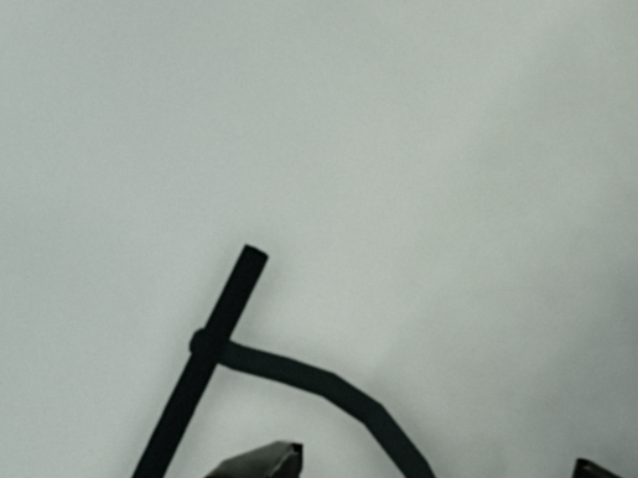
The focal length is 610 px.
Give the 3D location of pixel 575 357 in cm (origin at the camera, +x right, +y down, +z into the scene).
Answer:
(5.5, 2.5, 12.1)

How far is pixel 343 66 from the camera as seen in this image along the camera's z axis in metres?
0.149

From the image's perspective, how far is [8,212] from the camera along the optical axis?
0.485ft

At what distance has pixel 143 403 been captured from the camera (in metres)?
0.130

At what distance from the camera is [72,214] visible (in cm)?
14.6

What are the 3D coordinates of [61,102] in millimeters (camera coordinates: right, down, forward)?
(-55, -28, 155)

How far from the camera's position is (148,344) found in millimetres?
134

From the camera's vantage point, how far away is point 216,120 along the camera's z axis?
149 millimetres

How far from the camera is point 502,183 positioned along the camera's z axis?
13.5 centimetres

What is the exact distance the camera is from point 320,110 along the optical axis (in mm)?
146

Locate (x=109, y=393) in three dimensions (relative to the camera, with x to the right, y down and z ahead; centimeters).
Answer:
(-4.3, 3.4, 13.2)

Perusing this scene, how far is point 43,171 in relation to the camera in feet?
0.492
